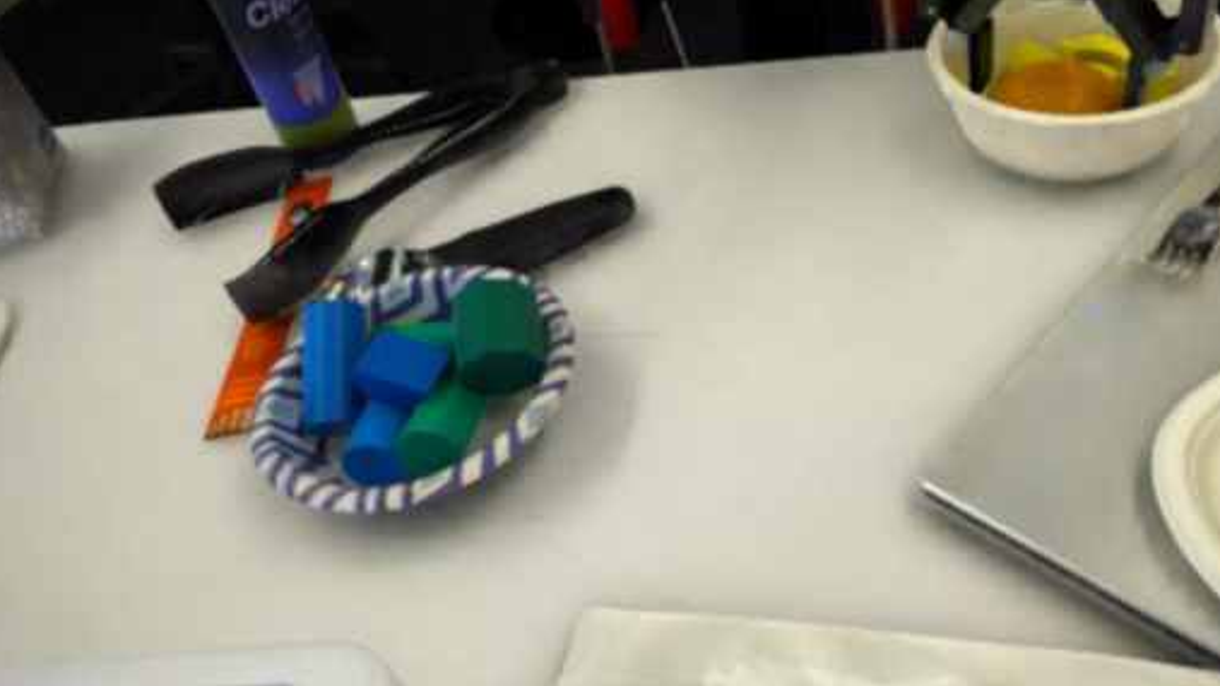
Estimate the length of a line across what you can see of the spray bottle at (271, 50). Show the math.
Actual size ~ 5.1 cm
Opposite edges: (240, 64), (317, 30)
Size in pixels = sqrt((317 - 240)**2 + (64 - 30)**2) = 84 px
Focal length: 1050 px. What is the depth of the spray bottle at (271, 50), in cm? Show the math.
Depth = focal length * actual size / size in pixels = 1050 * 5.1 / 84 = 63.8 cm
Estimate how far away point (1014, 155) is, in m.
0.556
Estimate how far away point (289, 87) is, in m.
0.658
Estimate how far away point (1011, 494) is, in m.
0.403
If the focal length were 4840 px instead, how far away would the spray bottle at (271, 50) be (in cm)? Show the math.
Depth = focal length * actual size / size in pixels = 4840 * 5.1 / 84 = 293.9 cm
